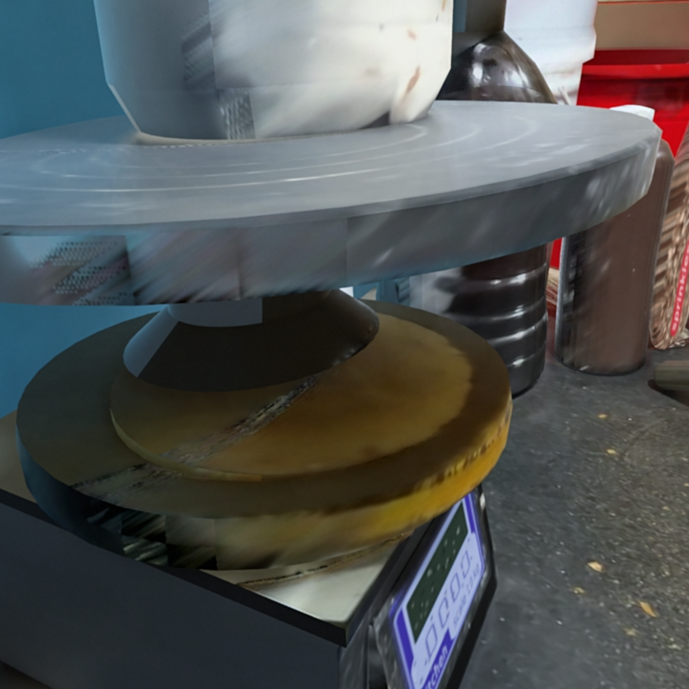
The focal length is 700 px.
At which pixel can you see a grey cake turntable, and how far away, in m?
(161, 204), 0.160 m

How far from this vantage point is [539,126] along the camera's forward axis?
239 millimetres

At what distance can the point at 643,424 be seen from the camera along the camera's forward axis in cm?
53.0

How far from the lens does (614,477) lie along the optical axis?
1.549ft

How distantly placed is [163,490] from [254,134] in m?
0.135

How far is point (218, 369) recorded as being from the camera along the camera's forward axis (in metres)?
0.259

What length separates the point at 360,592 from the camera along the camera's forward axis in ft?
0.742

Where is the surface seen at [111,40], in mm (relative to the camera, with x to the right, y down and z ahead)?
(-92, -120, 276)

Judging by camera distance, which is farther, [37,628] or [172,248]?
[37,628]

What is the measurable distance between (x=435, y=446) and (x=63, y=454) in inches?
5.25

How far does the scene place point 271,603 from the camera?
22.4 cm

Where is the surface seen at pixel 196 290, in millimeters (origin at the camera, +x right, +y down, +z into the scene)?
(-31, -11, 147)

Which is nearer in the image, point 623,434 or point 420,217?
point 420,217

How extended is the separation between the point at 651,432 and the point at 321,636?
380 millimetres

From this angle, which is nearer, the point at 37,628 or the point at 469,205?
the point at 469,205

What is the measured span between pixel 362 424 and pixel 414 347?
0.240 feet

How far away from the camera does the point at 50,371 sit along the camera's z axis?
0.316 meters

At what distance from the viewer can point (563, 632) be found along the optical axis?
35.7cm
